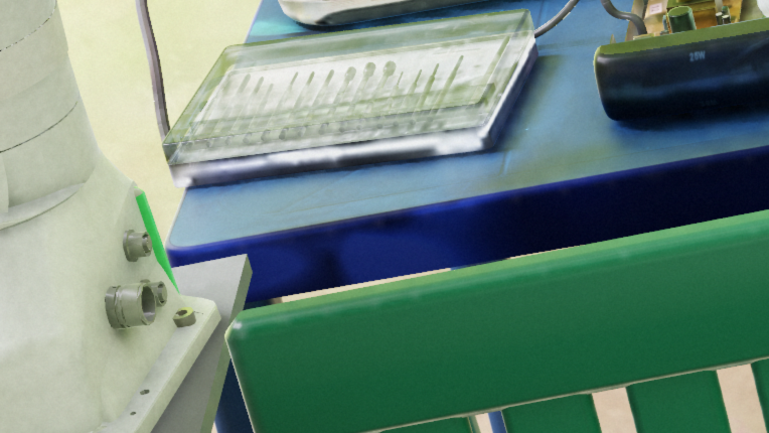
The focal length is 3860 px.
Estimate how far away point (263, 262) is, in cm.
221.5
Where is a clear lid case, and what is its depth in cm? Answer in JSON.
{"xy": [462, 67], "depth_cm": 229.0}
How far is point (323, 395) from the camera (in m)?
1.743
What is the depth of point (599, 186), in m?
2.182
